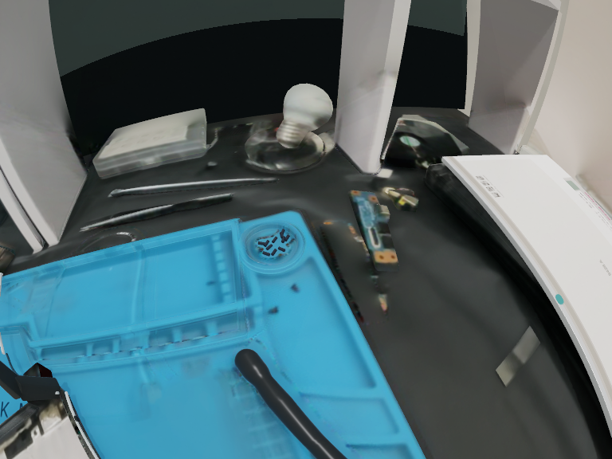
Measured point to point, the black handled screwdriver at (264,386) and the translucent plastic box at (184,127) are 26 cm apart.
Between the translucent plastic box at (184,127) and the black handled screwdriver at (264,386), the lens is nearest to the black handled screwdriver.
Going straight from the small circuit board at (375,240) to the white light bulb at (304,103) covers 15 cm.
Between the white light bulb at (304,103) and the point at (292,286), the object deeper in the scene is the white light bulb at (304,103).
Relative to the camera, the small circuit board at (375,240) sits at a depth of 18 cm.
The distance from the camera to the point at (71,339) is 11 cm.
From where the picture was taken, the point at (265,308) is about 14 cm away.
The z-distance from the camera to the point at (78,274) is 14 cm.
